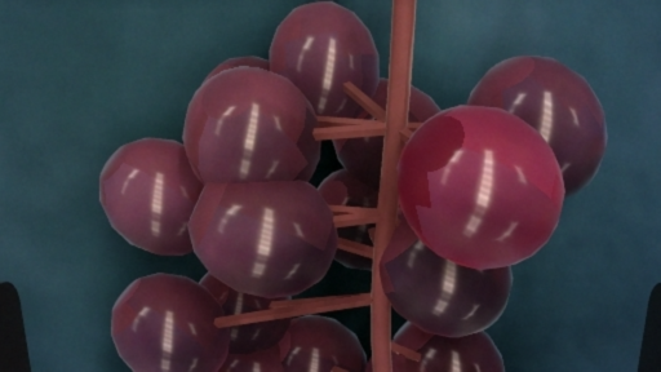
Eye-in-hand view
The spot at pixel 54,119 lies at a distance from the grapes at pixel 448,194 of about 3.1 inches.
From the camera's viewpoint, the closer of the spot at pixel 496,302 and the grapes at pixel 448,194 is the grapes at pixel 448,194.
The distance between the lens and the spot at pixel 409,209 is 3.2 inches.
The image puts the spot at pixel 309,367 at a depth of 4.8 inches.
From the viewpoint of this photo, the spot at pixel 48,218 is 5.1 inches away.
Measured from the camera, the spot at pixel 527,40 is 4.8 inches away.
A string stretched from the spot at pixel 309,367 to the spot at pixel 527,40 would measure 2.6 inches.
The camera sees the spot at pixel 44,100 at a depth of 4.8 inches.
